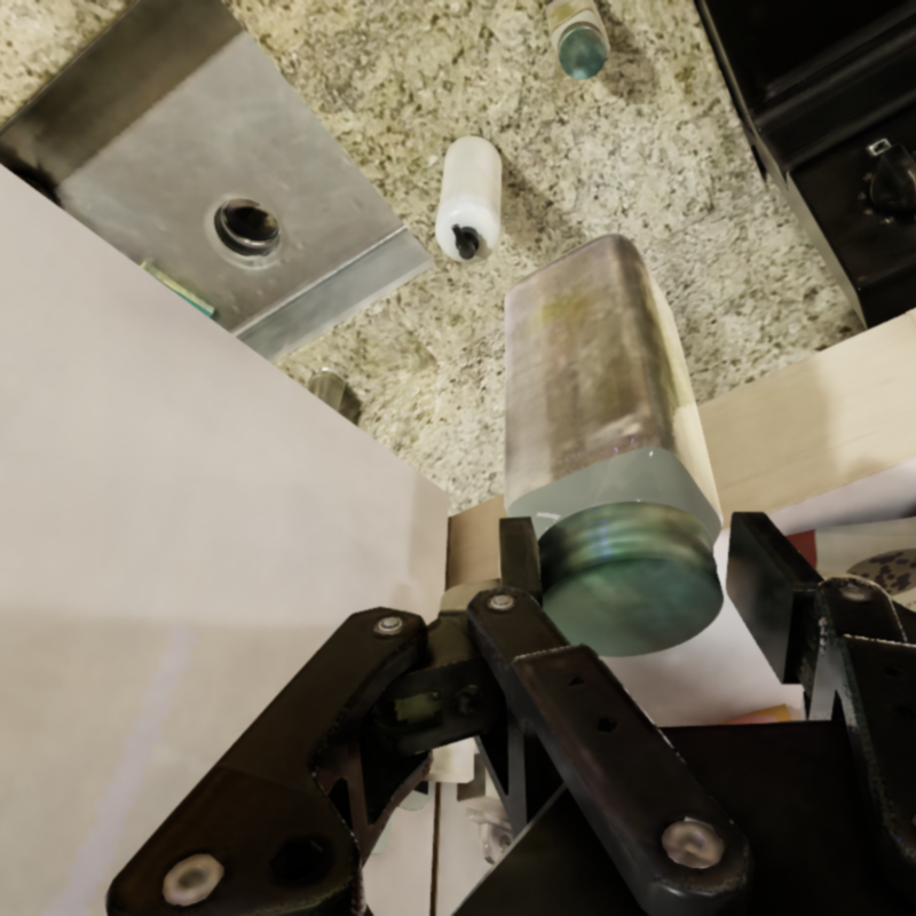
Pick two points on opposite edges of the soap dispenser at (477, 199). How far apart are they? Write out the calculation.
Actual span ~ 6.1 cm
Edges: (439, 199), (500, 200)
Span in pixels = sqrt((500 - 439)**2 + (200 - 199)**2) = 61 px
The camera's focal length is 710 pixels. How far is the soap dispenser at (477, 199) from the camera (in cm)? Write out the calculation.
Distance = focal length * actual span / span in pixels = 710 * 6.1 / 61 = 71.0 cm
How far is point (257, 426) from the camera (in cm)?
26.3
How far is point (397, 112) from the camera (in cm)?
77.7
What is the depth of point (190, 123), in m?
0.90
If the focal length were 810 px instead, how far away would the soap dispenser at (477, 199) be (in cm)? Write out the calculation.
Distance = focal length * actual span / span in pixels = 810 * 6.1 / 61 = 81.0 cm
